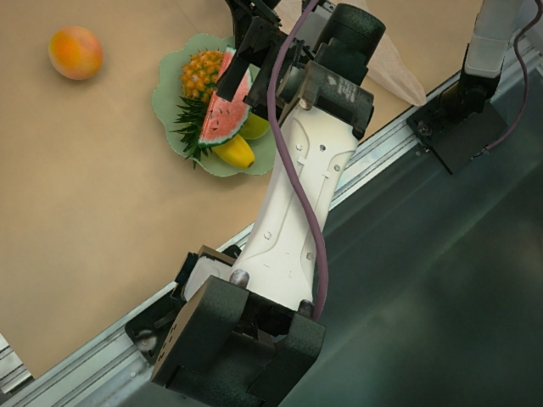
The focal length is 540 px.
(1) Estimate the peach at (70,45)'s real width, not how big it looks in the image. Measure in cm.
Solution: I'd say 7.5 cm.
